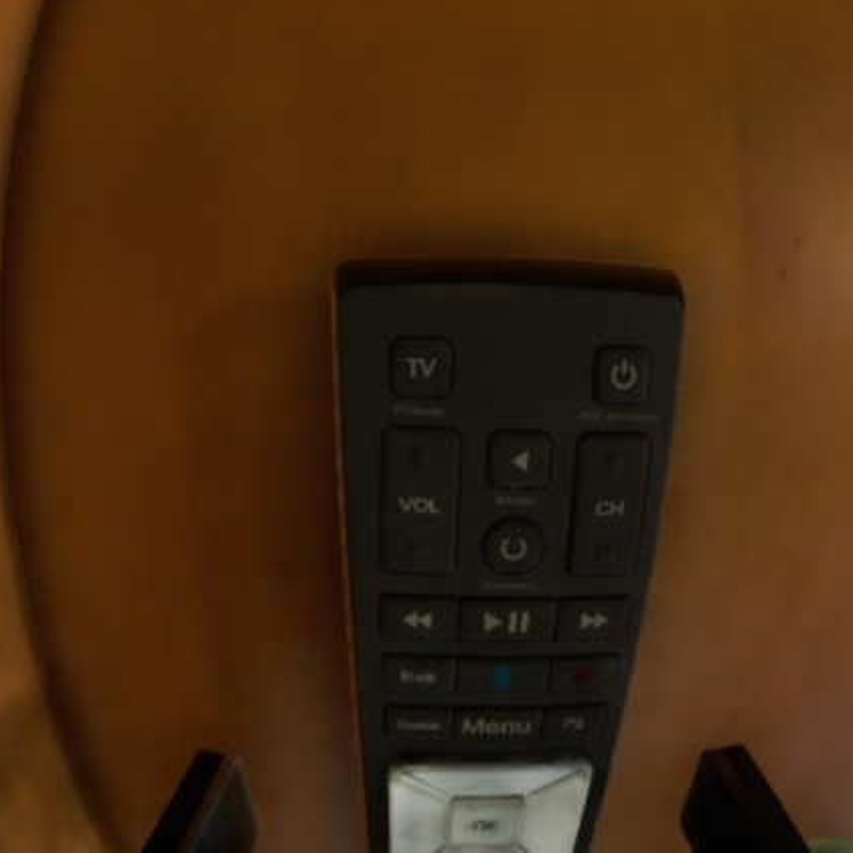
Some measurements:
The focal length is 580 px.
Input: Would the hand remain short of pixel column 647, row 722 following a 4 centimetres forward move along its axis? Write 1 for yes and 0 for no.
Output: 0
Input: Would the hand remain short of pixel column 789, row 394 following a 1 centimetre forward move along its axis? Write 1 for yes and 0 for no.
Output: 1
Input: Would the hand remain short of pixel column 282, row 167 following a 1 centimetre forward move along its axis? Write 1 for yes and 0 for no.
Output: 1
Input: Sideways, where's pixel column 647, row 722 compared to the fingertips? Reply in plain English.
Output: The lateral offset of pixel column 647, row 722 from the gripper fingertips is 4.1 centimetres right.
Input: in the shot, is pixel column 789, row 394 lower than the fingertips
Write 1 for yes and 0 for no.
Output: 0.
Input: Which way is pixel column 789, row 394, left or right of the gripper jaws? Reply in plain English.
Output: Pixel column 789, row 394 lies to the gripper's right.
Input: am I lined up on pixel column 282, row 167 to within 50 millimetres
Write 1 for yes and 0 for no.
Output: 0
